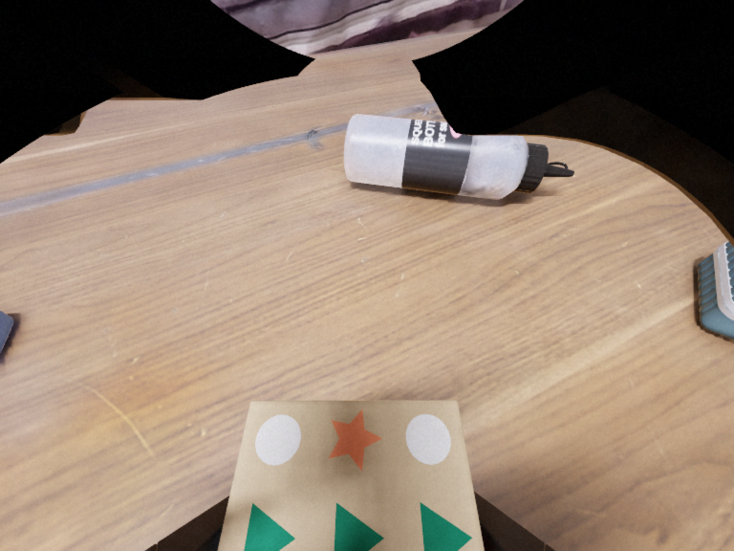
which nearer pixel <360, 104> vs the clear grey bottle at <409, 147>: The clear grey bottle at <409, 147>.
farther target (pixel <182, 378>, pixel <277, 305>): Pixel <277, 305>.
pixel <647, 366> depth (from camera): 19.6 centimeters.
